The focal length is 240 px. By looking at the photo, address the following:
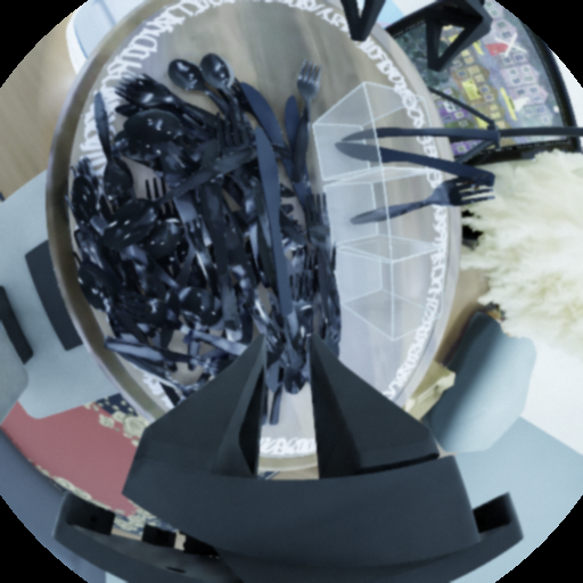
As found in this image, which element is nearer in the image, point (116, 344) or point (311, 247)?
point (116, 344)

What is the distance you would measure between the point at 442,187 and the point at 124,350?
32.3 cm

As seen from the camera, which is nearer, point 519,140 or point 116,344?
point 116,344

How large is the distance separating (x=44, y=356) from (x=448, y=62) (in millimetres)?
736

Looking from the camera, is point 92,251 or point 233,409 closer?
point 233,409

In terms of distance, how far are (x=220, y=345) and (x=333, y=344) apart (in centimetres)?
13.4

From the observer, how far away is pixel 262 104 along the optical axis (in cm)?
19.1

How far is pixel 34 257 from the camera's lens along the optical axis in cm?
25.5

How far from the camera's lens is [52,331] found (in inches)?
11.80

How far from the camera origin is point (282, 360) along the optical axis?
0.25 m

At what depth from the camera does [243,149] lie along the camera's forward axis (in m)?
0.17

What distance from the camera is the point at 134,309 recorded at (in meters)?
0.18

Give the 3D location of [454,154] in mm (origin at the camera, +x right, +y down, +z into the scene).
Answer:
(618, -519, 680)

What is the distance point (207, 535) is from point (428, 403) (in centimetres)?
108.2

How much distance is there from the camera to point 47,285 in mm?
276

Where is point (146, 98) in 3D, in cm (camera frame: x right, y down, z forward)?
(-13.4, -17.8, 14.7)

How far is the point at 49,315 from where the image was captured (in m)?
0.29
